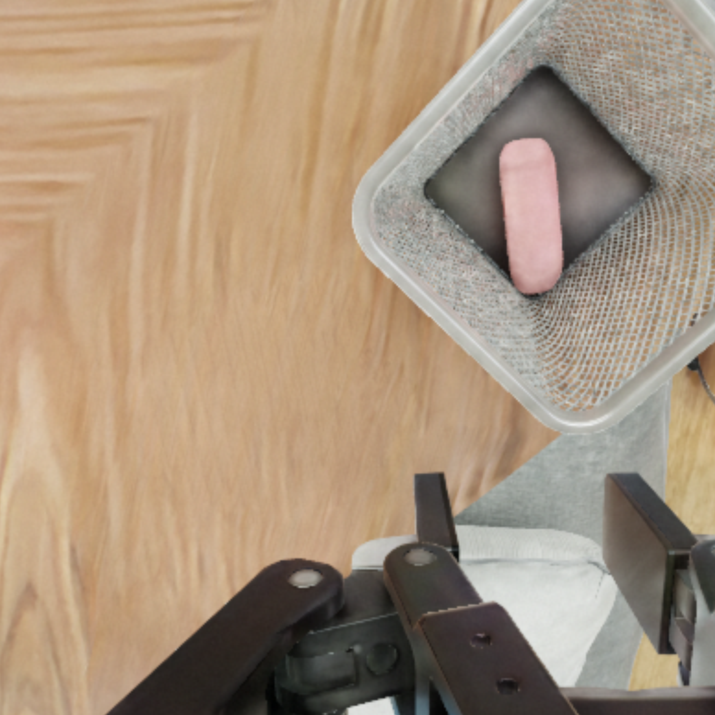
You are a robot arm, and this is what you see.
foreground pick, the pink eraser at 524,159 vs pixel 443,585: pixel 443,585
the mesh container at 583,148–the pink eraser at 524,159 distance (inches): 1.0
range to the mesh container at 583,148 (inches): 11.3
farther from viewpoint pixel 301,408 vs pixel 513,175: pixel 301,408
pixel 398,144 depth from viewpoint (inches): 7.4
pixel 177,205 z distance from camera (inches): 12.1
